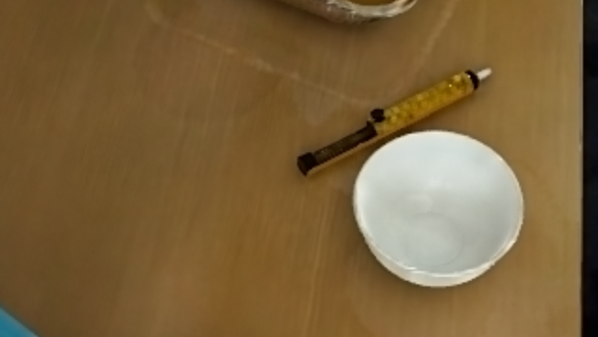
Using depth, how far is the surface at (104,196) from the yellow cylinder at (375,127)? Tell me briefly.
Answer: That's roughly 8.8 inches.
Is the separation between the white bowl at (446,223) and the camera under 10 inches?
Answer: No
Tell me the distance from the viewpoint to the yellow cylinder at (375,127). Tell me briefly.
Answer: It's about 34.9 inches away.
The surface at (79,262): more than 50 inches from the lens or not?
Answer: No
